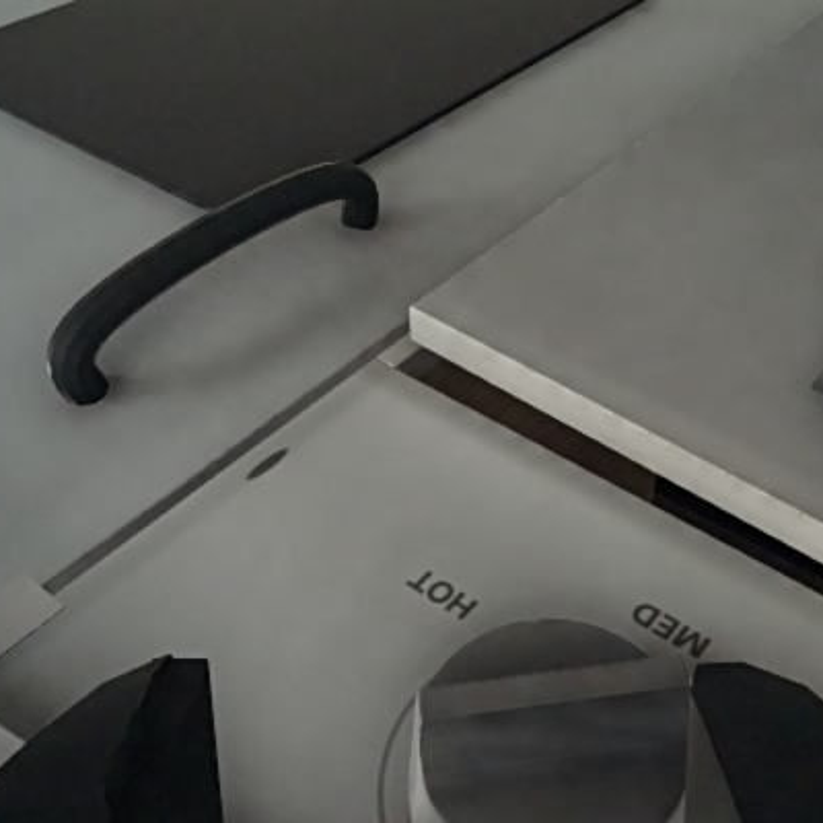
pixel <340, 710> side relative to gripper (left/right): left
pixel <774, 262> side relative to gripper (left/right): right
jaw tip to pixel <739, 610> distance (inches): 2.9
pixel <340, 710> forward offset from the jaw tips along the gripper's axis (inches): 1.7
pixel <774, 262> vertical alignment error from the tool axis, hand camera (inches; use signs: + is up): 1.6
viewer distance to pixel <774, 262> (inches): 8.8
